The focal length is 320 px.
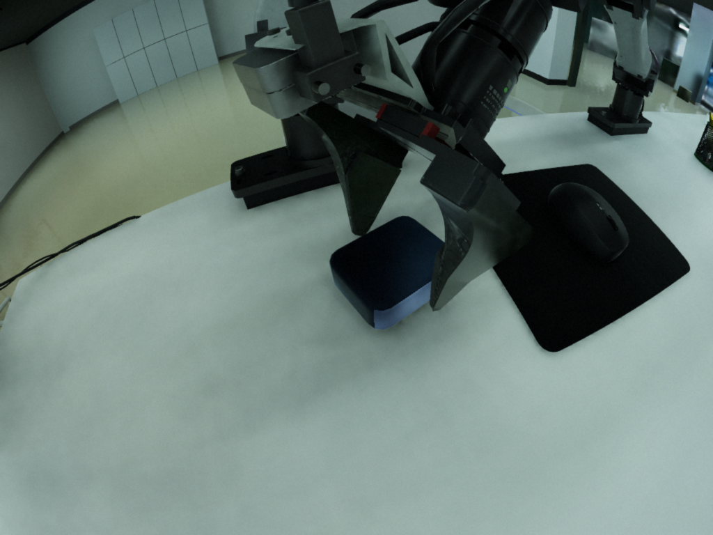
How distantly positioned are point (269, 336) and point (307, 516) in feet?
0.421

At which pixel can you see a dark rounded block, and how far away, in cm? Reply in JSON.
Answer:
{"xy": [392, 268], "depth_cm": 21.3}

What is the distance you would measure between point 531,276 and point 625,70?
493mm

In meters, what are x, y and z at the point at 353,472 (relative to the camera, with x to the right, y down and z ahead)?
(-0.002, 0.119, 0.157)

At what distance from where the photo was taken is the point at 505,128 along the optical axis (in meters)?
0.414

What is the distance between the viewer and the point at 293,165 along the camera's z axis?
320 mm

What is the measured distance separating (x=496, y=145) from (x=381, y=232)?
0.260 meters

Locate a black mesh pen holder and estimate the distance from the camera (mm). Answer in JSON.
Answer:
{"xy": [696, 155], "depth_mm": 382}

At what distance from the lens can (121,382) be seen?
19.9 cm

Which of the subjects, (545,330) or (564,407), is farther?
(545,330)

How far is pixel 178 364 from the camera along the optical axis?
0.686 ft

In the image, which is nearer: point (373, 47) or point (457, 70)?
point (373, 47)

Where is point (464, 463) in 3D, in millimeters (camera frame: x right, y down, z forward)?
(63, 115, 153)

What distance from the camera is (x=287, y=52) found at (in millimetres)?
93

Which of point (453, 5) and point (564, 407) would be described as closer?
point (453, 5)

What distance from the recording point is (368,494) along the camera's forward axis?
14.8cm

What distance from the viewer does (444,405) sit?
17.9cm

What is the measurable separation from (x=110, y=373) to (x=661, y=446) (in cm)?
44.1

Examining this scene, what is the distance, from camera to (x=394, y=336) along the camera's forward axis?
0.704 ft

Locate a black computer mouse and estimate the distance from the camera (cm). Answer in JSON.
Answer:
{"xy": [602, 244], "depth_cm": 22.1}
